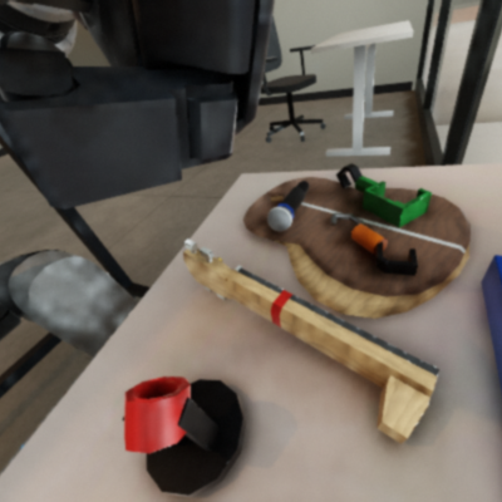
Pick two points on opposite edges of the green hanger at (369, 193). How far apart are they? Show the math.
True span ≈ 8.4 cm
Endpoints: (340, 183), (424, 213)
Apparent span = √((424 - 340)² + (213 - 183)²) = 89 px
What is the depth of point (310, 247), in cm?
20.2
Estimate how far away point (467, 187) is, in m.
0.24
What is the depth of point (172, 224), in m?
1.74
